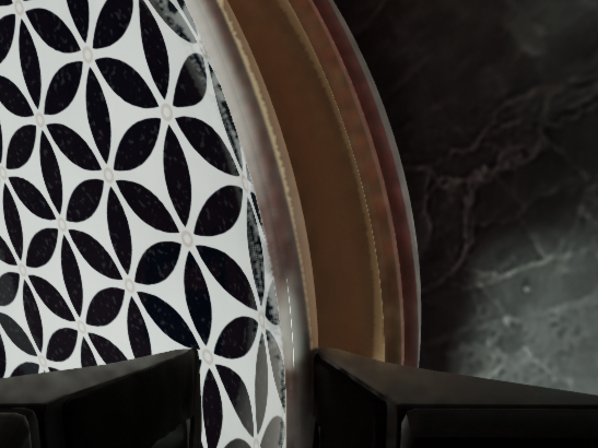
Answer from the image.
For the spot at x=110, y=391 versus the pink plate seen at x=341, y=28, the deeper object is the pink plate seen at x=341, y=28.
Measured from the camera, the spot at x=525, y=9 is 5.5 inches away.
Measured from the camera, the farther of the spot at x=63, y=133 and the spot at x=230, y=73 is the spot at x=63, y=133.
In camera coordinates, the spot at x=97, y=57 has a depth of 6.7 inches.
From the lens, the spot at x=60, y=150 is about 7.4 inches away.
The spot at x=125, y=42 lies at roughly 6.4 inches from the camera.
